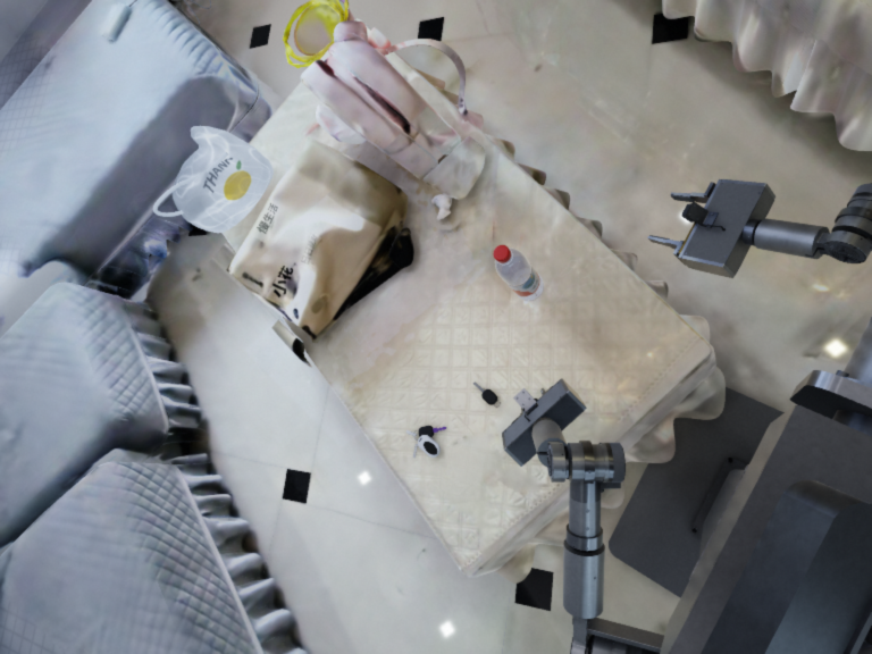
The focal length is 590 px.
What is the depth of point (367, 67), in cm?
123.0
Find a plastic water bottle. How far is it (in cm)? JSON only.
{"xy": [530, 287], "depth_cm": 119.6}
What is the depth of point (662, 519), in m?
1.407
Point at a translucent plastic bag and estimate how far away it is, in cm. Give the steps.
Pixel: (236, 186)
Endpoints: (196, 226), (238, 138)
Size in the image = sqrt((238 - 196)^2 + (226 - 138)^2) = 98 px
Real size: about 26.1 cm
Depth = focal length * real size / size in the image = 590 * 26.1 / 98 = 157.1 cm
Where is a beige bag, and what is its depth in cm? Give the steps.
Pixel: (346, 221)
Endpoints: (271, 309), (366, 167)
Size in the image = sqrt((366 - 271)^2 + (309 - 167)^2) = 171 px
Real size: about 41.9 cm
Depth = focal length * real size / size in the image = 590 * 41.9 / 171 = 144.6 cm
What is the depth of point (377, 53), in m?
1.226
